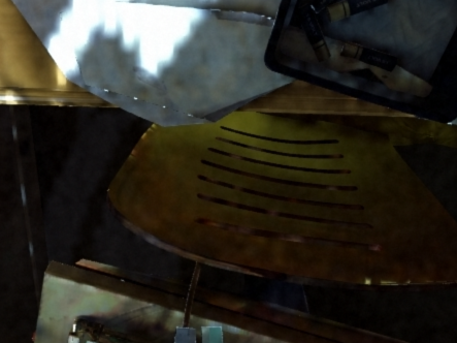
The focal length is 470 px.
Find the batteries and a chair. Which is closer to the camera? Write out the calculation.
Batteries: pixel (331, 12), depth: about 40.3 cm
Chair: pixel (335, 214), depth: about 56.4 cm
Depths: 40.3 < 56.4
Closer to the camera: batteries
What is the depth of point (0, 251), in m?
1.202
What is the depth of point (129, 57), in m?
0.448
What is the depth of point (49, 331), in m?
0.608
